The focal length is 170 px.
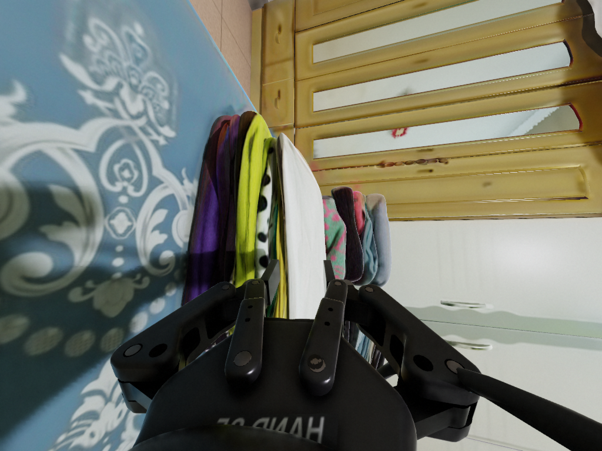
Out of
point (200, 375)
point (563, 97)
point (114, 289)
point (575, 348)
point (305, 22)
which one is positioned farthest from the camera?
point (305, 22)

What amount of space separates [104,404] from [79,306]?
8.5 cm

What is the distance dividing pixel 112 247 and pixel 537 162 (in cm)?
140.0

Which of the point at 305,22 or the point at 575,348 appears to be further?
the point at 305,22

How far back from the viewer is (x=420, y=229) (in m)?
0.841

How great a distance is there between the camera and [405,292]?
0.835 metres

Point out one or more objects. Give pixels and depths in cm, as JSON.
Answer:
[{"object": "white folded shirt", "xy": [293, 173], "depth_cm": 24.7}, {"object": "lime folded shirt", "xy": [246, 150], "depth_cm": 21.6}]

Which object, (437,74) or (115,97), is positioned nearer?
(115,97)

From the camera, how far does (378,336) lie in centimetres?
9.9

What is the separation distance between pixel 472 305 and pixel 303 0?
1989 millimetres

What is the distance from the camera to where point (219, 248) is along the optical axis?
21.4cm

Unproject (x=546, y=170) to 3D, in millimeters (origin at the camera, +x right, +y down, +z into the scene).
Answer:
(1082, -242, 766)

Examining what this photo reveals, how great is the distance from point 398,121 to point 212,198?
3.608ft

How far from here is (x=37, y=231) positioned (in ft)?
0.365

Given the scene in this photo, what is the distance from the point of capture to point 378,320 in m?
0.109

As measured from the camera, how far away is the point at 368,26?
3.316ft

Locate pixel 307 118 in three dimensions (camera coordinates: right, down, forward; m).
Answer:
(0.038, -0.655, 1.062)

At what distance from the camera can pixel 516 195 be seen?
0.785 meters
